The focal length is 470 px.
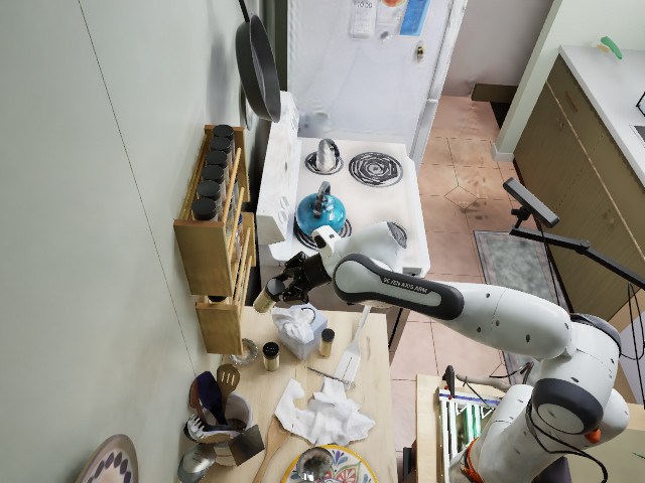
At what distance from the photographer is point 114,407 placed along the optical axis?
2.164ft

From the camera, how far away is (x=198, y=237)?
0.907 meters

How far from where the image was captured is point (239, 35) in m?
1.093

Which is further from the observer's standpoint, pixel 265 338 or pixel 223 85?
pixel 265 338

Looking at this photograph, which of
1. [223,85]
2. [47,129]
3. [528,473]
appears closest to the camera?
[47,129]

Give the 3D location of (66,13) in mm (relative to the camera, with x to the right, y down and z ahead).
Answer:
(-261, -232, 473)

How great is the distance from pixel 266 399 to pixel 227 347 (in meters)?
0.256

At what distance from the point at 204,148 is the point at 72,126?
0.576 metres

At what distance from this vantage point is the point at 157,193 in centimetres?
78.4

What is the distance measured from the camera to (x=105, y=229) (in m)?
0.594

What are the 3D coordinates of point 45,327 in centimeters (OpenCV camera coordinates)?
(-28.1, 8.8, 47.3)

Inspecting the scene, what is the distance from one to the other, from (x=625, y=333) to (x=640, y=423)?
931mm

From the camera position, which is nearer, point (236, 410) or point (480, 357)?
point (236, 410)

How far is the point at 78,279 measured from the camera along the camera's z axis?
0.532m

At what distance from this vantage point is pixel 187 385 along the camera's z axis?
108.1cm

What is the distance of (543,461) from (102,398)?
0.827 m

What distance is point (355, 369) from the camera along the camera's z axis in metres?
1.471
